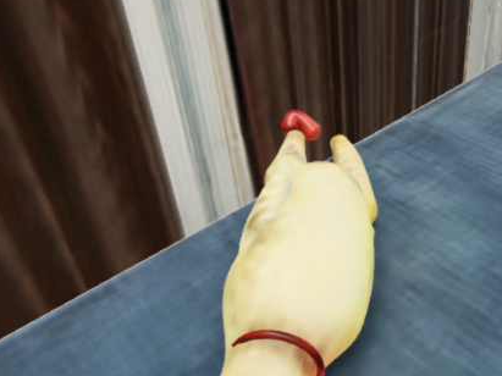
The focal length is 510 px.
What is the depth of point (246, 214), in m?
0.170
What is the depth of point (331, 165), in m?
0.148
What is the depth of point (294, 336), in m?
0.104
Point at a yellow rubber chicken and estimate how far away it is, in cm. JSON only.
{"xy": [308, 300], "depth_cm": 10.7}
